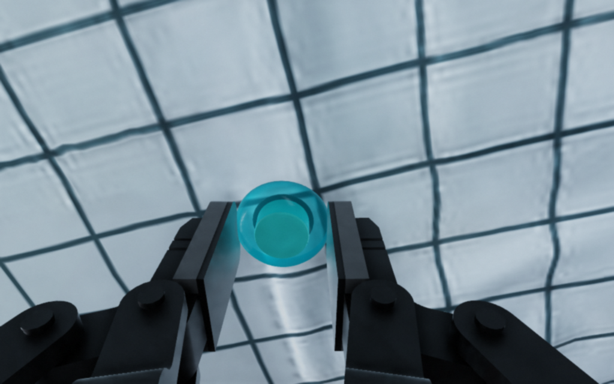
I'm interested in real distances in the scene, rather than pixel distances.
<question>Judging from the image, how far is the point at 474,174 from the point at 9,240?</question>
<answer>around 194 mm</answer>
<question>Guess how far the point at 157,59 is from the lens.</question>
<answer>around 128 mm</answer>
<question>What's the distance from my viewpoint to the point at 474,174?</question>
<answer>around 148 mm</answer>
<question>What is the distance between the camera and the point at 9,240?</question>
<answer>around 162 mm</answer>
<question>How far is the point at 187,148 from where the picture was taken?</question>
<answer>around 143 mm</answer>
